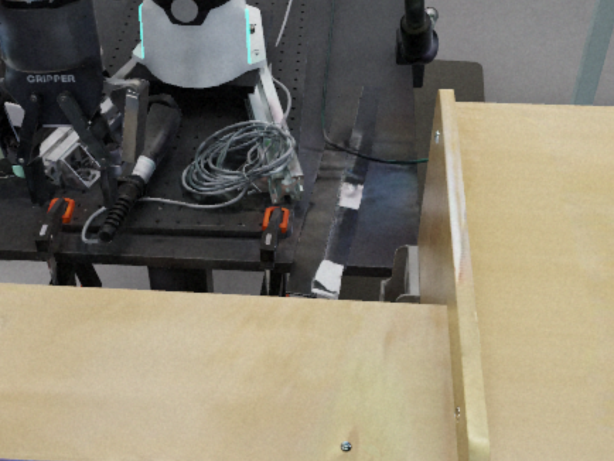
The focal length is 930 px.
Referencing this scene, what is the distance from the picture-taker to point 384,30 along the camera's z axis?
1502 millimetres

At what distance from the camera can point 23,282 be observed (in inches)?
80.77

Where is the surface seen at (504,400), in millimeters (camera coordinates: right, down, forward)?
(119, 103, 564)

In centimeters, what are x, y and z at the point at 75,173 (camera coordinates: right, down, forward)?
(-28.8, -7.1, 115.5)

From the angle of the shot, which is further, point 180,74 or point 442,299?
point 180,74

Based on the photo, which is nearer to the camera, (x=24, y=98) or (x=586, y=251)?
(x=586, y=251)

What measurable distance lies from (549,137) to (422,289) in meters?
0.172

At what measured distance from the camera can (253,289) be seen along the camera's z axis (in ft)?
6.706

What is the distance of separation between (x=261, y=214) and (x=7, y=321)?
532 millimetres

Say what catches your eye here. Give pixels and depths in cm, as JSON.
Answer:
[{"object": "coiled grey cable", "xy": [283, 160], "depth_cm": 112.9}]

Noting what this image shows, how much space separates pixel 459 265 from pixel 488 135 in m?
0.182

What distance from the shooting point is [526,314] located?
2.031ft

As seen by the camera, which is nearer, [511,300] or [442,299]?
[511,300]

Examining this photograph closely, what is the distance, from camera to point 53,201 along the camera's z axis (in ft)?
3.722

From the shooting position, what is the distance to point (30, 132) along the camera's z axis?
72.5cm

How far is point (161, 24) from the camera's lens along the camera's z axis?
1227mm

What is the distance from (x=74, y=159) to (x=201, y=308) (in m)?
0.589

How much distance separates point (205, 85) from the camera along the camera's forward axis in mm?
1255
